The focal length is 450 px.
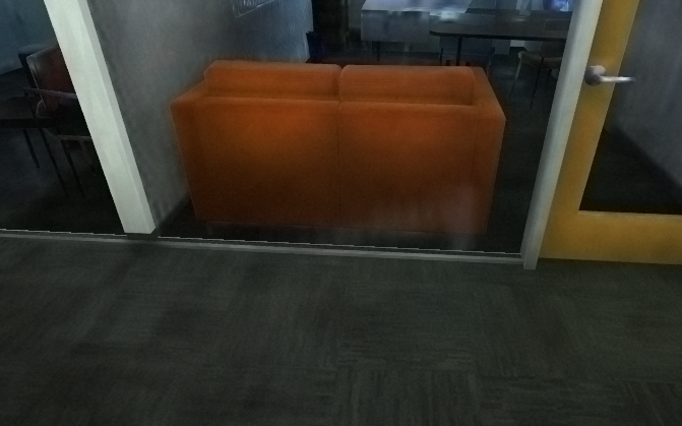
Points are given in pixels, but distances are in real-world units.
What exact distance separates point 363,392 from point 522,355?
624mm

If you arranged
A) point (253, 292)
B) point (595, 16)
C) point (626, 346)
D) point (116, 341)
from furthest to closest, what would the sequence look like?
point (253, 292) → point (116, 341) → point (626, 346) → point (595, 16)

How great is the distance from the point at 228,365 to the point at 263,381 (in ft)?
0.53

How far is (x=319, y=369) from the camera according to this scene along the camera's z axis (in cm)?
164.6

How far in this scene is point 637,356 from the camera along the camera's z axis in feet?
5.28

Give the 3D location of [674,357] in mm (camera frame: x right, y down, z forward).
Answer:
(1269, 553, 1594)

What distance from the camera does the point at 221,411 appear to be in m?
1.52

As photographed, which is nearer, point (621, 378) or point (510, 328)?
point (621, 378)

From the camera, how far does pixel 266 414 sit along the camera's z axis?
4.932 feet

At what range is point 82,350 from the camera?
70.46 inches

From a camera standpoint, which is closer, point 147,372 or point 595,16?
point 595,16

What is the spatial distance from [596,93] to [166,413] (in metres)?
1.95

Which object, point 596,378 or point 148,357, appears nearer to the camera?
point 596,378

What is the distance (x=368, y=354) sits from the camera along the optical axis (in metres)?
1.69

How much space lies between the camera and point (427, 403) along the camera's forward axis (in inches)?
58.99

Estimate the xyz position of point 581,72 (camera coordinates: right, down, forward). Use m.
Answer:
(0.890, -0.511, 1.596)

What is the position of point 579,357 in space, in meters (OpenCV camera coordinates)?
(0.908, 0.551, 1.621)

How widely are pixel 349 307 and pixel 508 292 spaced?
0.71m

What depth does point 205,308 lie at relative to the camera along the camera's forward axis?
6.407 feet

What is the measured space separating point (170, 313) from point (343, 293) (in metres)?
0.72

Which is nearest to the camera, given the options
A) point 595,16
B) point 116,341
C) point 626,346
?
point 595,16

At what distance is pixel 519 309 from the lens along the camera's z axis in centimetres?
185.2

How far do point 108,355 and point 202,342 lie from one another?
0.34m
